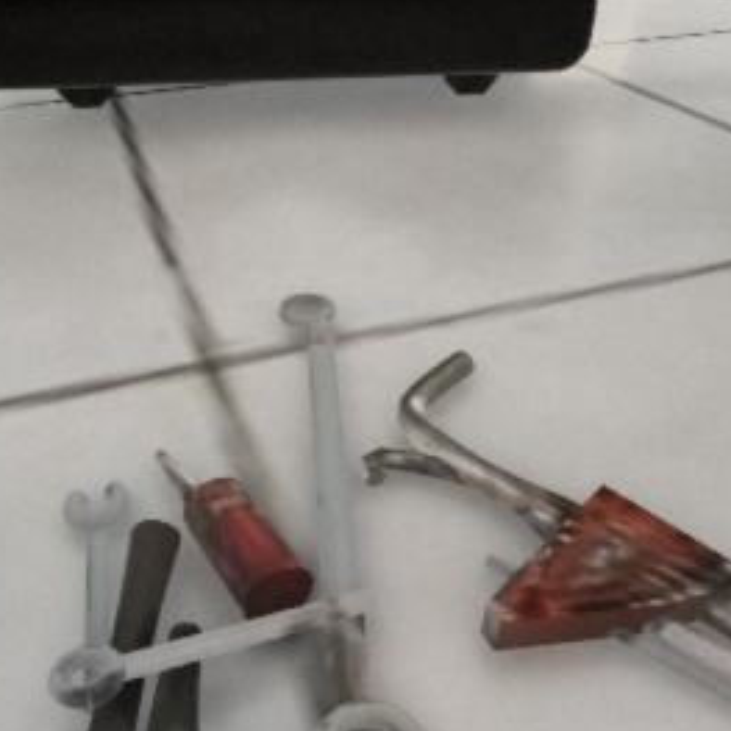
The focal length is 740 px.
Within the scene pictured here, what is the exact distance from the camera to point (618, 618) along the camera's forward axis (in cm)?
21.7

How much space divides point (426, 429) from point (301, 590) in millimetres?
86

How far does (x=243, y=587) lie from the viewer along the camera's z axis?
0.689ft

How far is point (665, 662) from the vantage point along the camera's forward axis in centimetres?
21.3

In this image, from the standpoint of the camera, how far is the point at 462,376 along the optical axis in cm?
31.8

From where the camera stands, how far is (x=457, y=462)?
269 mm

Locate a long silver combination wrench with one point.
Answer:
(351, 640)

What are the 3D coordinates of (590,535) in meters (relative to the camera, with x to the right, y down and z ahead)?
(0.069, 0.054, 0.237)

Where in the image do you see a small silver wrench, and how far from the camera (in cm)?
(176, 657), 19.1 cm

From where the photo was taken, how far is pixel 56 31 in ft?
1.738

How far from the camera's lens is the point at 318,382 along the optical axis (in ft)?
1.024

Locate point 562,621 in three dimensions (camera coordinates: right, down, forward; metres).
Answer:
(0.055, 0.074, 0.213)

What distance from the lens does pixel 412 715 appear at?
193mm
